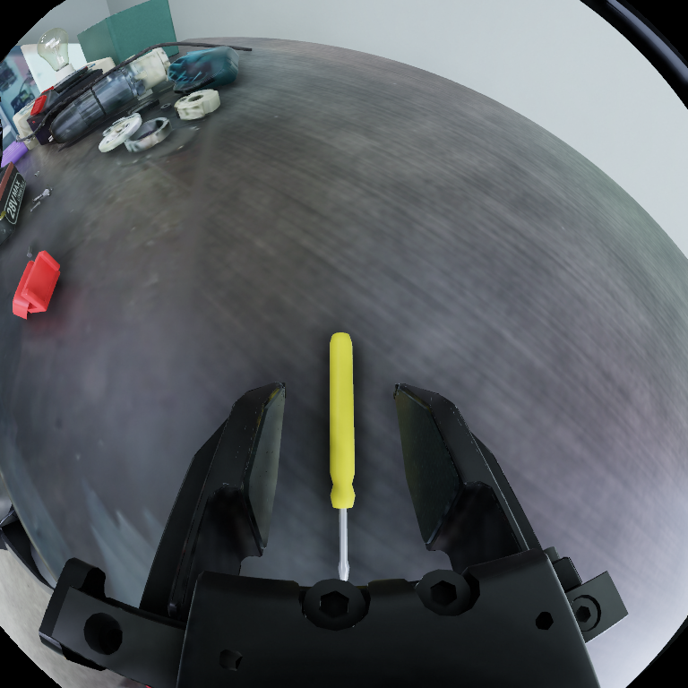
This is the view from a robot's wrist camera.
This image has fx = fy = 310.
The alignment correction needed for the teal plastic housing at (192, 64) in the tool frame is 0.146 m left and 0.233 m up.
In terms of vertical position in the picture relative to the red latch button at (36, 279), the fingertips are further down.
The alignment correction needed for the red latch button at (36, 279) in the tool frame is 0.161 m left and 0.045 m up.
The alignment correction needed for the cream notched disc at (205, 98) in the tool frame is 0.106 m left and 0.162 m up.
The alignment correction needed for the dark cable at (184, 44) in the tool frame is 0.168 m left and 0.279 m up.
